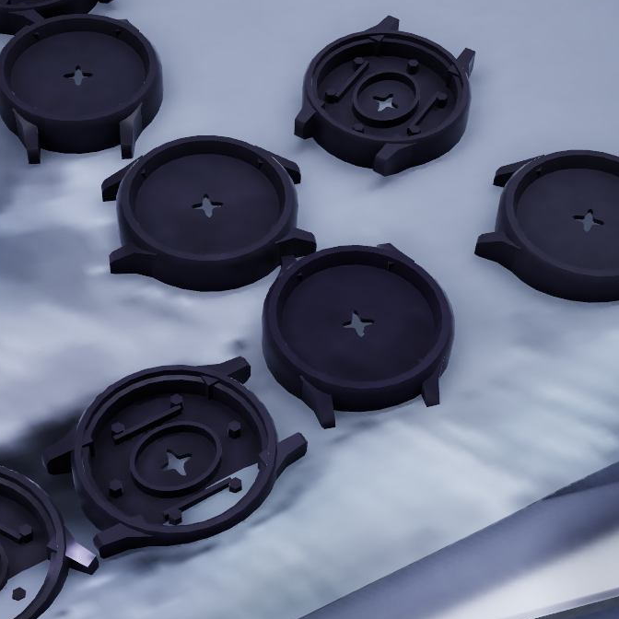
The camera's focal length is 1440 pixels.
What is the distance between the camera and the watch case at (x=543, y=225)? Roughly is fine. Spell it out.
thirty-nine centimetres
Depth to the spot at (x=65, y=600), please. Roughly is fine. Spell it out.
thirty-one centimetres
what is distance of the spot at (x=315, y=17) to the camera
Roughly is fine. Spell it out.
forty-five centimetres
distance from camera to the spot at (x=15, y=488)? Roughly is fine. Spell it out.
thirty-three centimetres
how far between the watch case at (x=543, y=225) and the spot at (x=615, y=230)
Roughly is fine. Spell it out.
two centimetres
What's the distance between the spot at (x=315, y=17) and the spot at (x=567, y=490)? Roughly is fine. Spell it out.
seventeen centimetres
